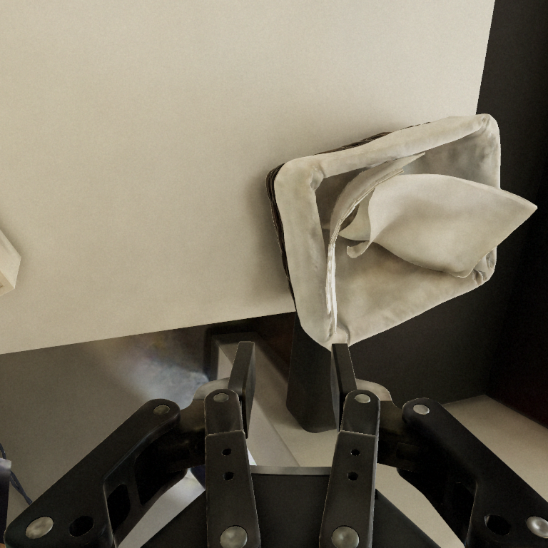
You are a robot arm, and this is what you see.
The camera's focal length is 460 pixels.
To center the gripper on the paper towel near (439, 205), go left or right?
right
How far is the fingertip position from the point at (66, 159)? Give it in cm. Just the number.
21.5
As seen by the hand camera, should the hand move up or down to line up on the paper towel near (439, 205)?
up
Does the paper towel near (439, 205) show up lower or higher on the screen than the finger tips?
higher
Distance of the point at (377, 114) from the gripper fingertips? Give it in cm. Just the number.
27.6
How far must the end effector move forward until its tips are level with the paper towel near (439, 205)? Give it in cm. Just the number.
17.0
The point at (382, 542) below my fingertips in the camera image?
yes
